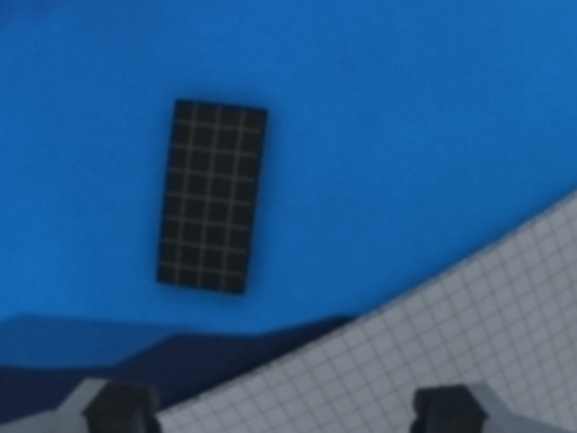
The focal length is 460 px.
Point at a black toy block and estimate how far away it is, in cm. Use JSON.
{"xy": [216, 181], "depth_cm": 15.0}
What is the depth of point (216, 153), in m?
0.148
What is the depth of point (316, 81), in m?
0.152
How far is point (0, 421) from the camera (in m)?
0.165
